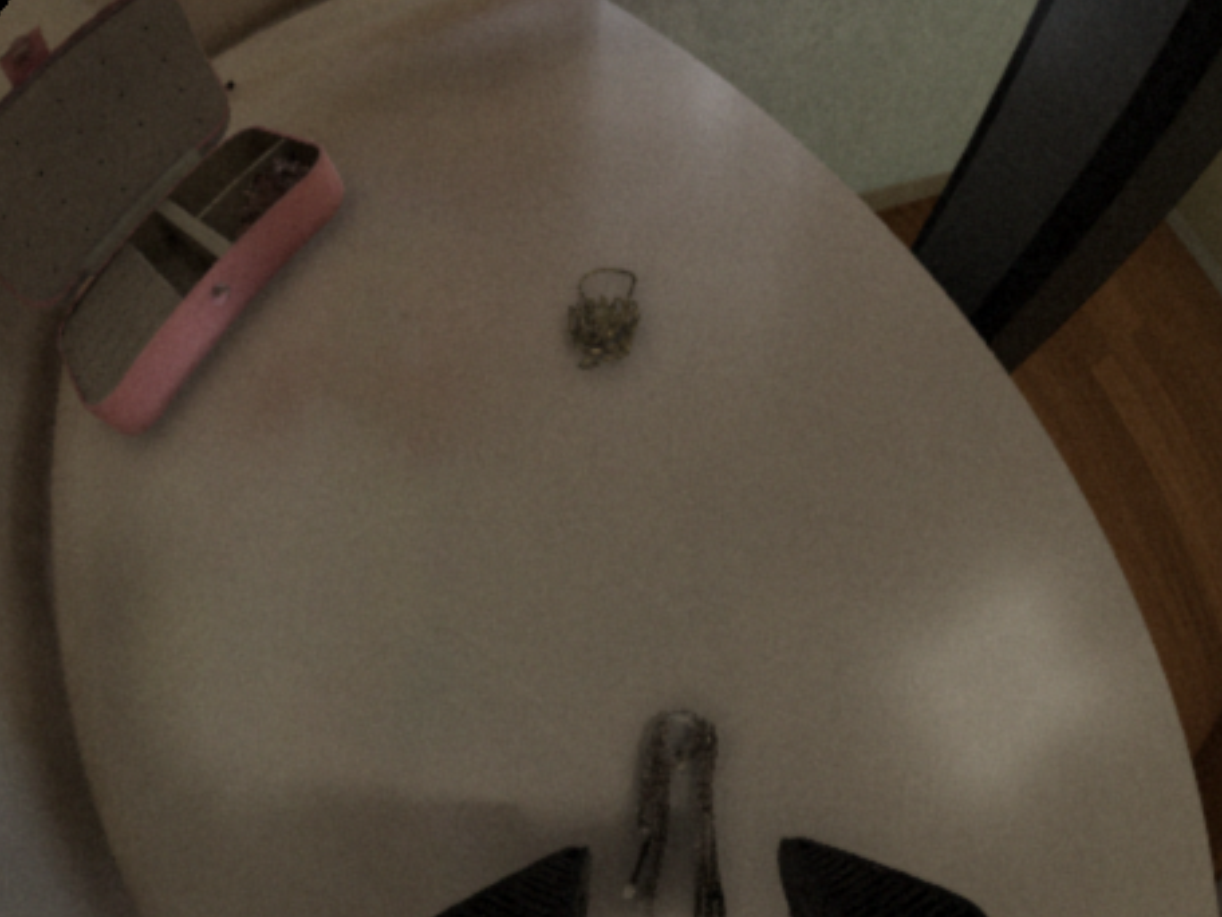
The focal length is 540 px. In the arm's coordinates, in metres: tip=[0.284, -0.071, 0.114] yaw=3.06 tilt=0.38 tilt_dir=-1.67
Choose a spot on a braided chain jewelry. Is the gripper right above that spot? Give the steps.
Braided chain jewelry: at (706, 816)
Where the gripper would land: (678, 827)
Error right in the image ~ 0.007 m
Error up in the image ~ 0.005 m
Image right, in the arm's axes = (cos(yaw), sin(yaw)) = (cos(3.06), sin(3.06)) = (-0.997, 0.082)
Image up, in the arm's axes = (-sin(yaw), cos(yaw)) = (-0.082, -0.997)
Move = error right * image right + error up * image up = 0.007 * (-0.997, 0.082) + 0.005 * (-0.082, -0.997) = (-0.007, -0.004) m
Target = tip + move = (0.284, -0.071) + (-0.007, -0.004) = (0.277, -0.075) m
Distance to move = sqrt((-0.007)**2 + (-0.004)**2) = 0.008 m
Lined up (within 0.02 m)? 0.008 < 0.02, so yes
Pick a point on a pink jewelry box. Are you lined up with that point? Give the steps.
Pink jewelry box: at (95, 207)
Where the gripper would land: (678, 827)
Error right in the image ~ -0.293 m
Error up in the image ~ 0.228 m
Image right, in the arm's axes = (cos(yaw), sin(yaw)) = (cos(3.06), sin(3.06)) = (-0.997, 0.082)
Image up, in the arm's axes = (-sin(yaw), cos(yaw)) = (-0.082, -0.997)
Move = error right * image right + error up * image up = -0.293 * (-0.997, 0.082) + 0.228 * (-0.082, -0.997) = (0.273, -0.251) m
Target = tip + move = (0.284, -0.071) + (0.273, -0.251) = (0.557, -0.322) m
Distance to move = sqrt(0.273**2 + (-0.251)**2) = 0.371 m
Lined up (within 0.02 m)? 0.371 >= 0.02, so no
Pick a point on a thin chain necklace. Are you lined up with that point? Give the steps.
Thin chain necklace: at (590, 323)
Where the gripper would land: (678, 827)
Error right in the image ~ -0.028 m
Error up in the image ~ 0.156 m
Image right, in the arm's axes = (cos(yaw), sin(yaw)) = (cos(3.06), sin(3.06)) = (-0.997, 0.082)
Image up, in the arm's axes = (-sin(yaw), cos(yaw)) = (-0.082, -0.997)
Move = error right * image right + error up * image up = -0.028 * (-0.997, 0.082) + 0.156 * (-0.082, -0.997) = (0.015, -0.158) m
Target = tip + move = (0.284, -0.071) + (0.015, -0.158) = (0.299, -0.229) m
Distance to move = sqrt(0.015**2 + (-0.158)**2) = 0.159 m
Lined up (within 0.02 m)? 0.159 >= 0.02, so no
